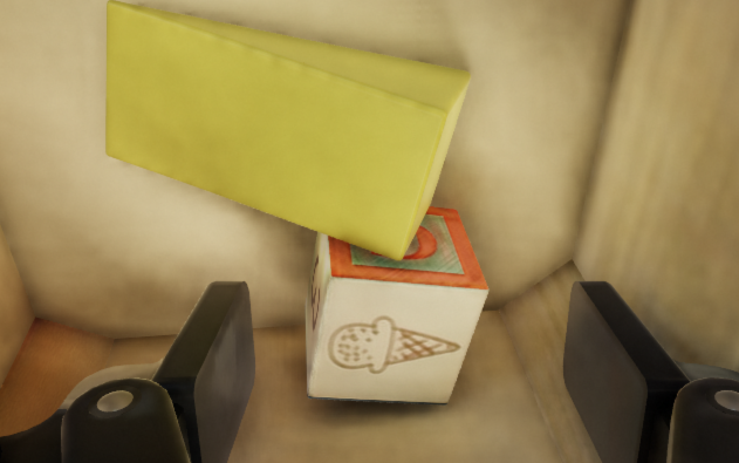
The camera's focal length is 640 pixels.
Q1. For this image, is the yellow block near (x=282, y=100) less than 2.6 inches away from the camera? Reply YES or NO.
A1. NO.

Q2. Under 2 inches from the camera, pixel (x=339, y=209)? Reply YES or NO.
A2. NO.

Q3. Distance from camera: which is greater, pixel (x=526, y=379) or pixel (x=197, y=36)? Use a full sentence.
A3. As for pixel (x=526, y=379) and pixel (x=197, y=36), the farther away is pixel (x=526, y=379).

Q4. What's the distance from my viewpoint to pixel (x=717, y=413), in inches? Round it. Use a full sentence.
A4. The camera's distance to pixel (x=717, y=413) comes out to 3 inches.

Q5. What distance is pixel (x=551, y=345) from the camera at, in inches? Round it. Use a full sentence.
A5. The camera is separated from pixel (x=551, y=345) by 5 inches.

Q6. What depth would a depth sensor at the camera report for pixel (x=25, y=13), in inches? Round it. Use a full sentence.
A6. The camera depth at pixel (x=25, y=13) is 4 inches.

Q7. Estimate how far from the lens pixel (x=548, y=267) is. Report lengths in inches. Round it. Use a full sentence.
A7. The depth of pixel (x=548, y=267) is 6 inches.

